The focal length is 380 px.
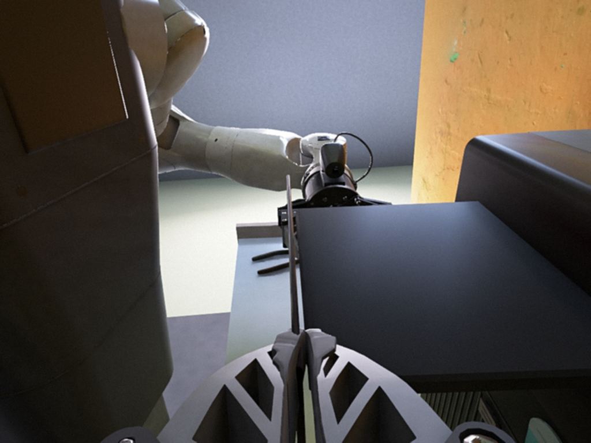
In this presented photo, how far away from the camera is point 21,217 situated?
191mm

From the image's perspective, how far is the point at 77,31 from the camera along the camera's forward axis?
219mm

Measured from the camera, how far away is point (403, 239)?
0.186 m

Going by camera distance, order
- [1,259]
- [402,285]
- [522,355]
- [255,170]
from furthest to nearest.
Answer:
[255,170] → [1,259] → [402,285] → [522,355]

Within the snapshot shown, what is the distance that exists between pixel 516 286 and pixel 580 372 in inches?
1.63

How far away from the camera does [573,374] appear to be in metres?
0.112

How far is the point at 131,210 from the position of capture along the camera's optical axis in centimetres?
28.4

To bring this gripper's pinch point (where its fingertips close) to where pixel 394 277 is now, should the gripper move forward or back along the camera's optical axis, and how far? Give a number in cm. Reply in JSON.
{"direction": "forward", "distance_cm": 4.1}

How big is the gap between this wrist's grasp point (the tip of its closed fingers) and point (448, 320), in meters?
0.056

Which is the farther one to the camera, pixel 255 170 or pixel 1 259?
pixel 255 170

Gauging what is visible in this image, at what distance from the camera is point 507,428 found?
0.201 metres

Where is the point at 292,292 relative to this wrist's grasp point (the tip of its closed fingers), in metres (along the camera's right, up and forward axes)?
(-0.002, 0.019, 0.004)

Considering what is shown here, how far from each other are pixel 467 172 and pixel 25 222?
25.2 cm

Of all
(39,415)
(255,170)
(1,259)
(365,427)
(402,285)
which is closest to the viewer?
(365,427)

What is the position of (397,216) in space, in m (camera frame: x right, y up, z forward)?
(0.057, 0.003, 0.208)

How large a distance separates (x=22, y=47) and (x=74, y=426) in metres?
0.244

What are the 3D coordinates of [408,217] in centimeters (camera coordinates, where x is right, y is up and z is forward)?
(6.2, 0.2, 20.7)

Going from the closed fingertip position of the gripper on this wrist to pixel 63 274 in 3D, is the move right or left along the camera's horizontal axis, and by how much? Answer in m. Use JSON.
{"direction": "left", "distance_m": 0.140}

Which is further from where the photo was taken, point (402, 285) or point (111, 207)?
point (111, 207)

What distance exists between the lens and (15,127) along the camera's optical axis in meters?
0.186

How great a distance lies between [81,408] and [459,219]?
27.9 centimetres

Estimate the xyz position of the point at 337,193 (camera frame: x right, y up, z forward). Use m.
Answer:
(0.053, 0.035, 0.473)

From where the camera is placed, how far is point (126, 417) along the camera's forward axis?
0.312 meters

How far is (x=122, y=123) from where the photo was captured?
0.264 metres

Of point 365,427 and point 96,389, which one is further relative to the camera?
point 96,389

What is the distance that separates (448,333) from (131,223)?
24.0 centimetres

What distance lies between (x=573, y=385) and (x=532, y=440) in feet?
0.292
